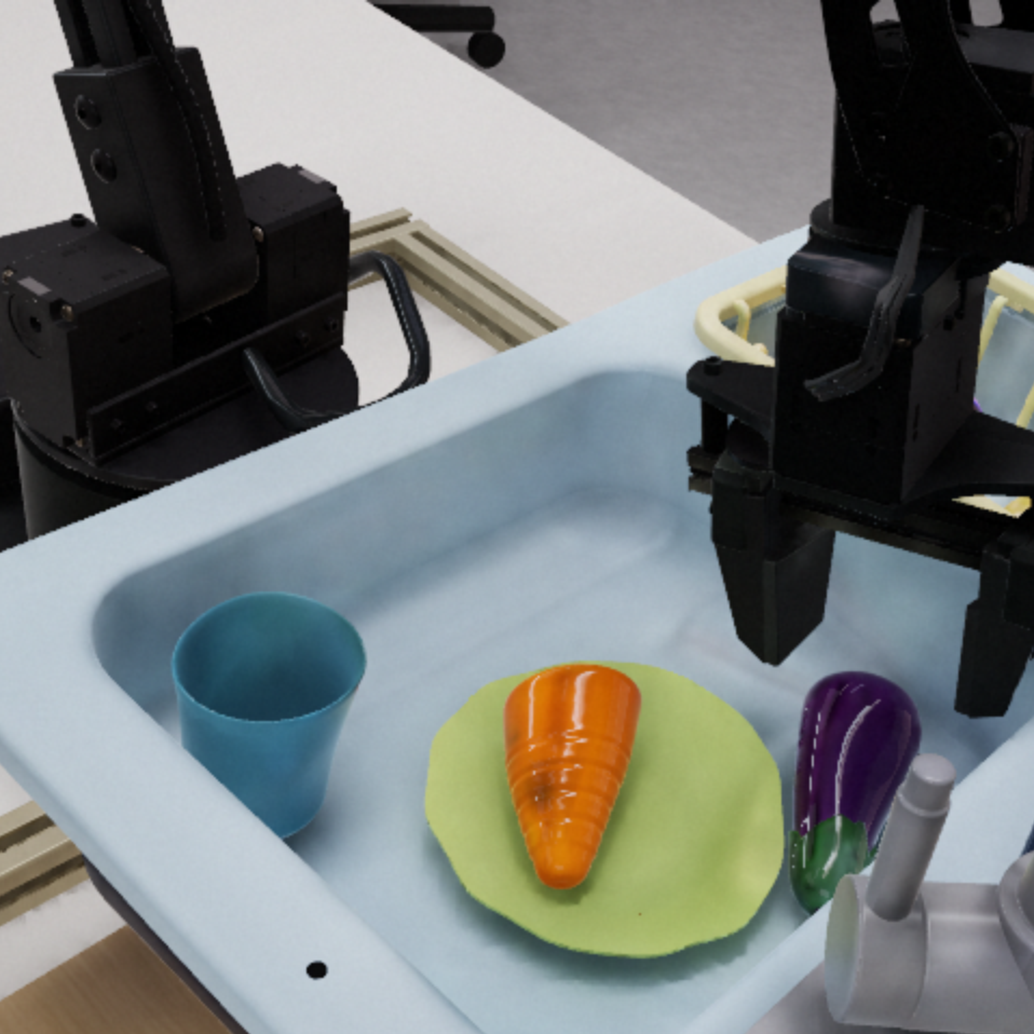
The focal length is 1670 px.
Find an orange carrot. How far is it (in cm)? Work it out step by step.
Pixel: (547, 735)
Endpoints: (572, 664), (572, 887)
Apparent span = 887 - 664 = 223 px
Actual span ≈ 5.0 cm
Depth = focal length · actual span / apparent span = 1670 · 5.0 / 223 = 37.4 cm
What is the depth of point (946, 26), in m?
0.285
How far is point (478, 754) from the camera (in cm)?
38.8
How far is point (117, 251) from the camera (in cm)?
45.0
